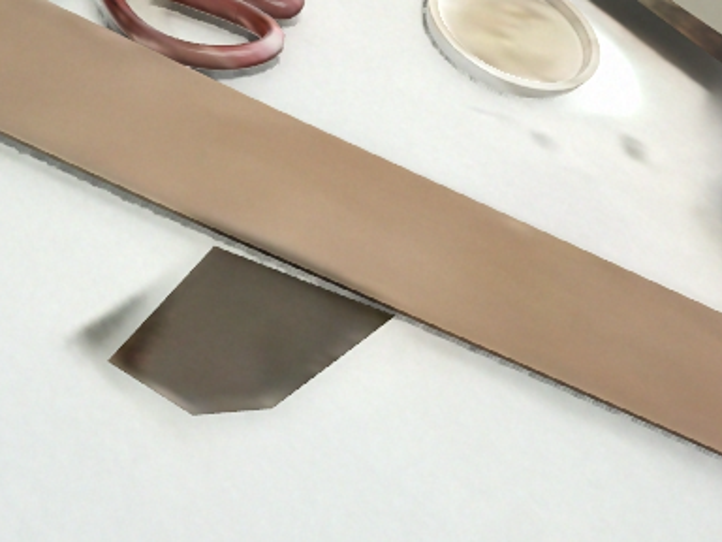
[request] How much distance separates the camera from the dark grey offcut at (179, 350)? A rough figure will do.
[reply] 0.14m
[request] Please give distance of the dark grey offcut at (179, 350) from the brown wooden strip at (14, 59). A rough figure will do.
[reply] 0.15m
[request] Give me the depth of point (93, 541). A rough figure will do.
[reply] 0.11m
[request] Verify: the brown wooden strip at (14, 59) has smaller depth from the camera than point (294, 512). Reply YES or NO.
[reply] NO
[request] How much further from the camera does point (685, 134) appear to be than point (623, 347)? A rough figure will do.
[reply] 0.09m
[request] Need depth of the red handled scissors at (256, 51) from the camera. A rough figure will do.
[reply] 0.19m
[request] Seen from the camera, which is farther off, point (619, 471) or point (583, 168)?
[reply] point (583, 168)
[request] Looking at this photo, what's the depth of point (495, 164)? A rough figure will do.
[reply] 0.22m
